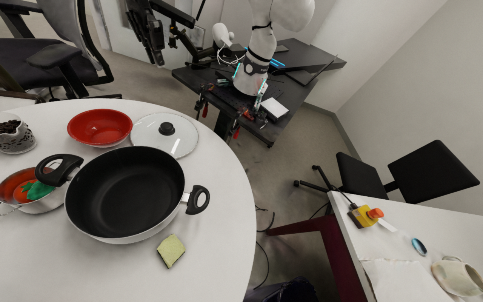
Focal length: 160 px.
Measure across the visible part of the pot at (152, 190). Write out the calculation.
Real size: about 24.7 cm
Edges: (118, 148), (128, 243)
Size in pixels = sqrt((128 - 118)^2 + (243 - 148)^2) = 96 px
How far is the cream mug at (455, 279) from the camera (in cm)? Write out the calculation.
Real size: about 14.1 cm
Edges: (444, 290), (471, 266)
Size in pixels = sqrt((471 - 444)^2 + (290 - 266)^2) = 36 px
Depth = focal length * real size / size in pixels = 160 * 14.1 / 36 = 62.7 cm
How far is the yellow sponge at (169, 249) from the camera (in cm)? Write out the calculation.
Real size: about 6.0 cm
Edges: (162, 240), (177, 259)
Size in pixels = sqrt((177 - 162)^2 + (259 - 240)^2) = 24 px
Depth = focal length * real size / size in pixels = 160 * 6.0 / 24 = 40.0 cm
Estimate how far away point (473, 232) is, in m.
0.981
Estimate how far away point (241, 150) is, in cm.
175.2
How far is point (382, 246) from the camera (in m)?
0.667
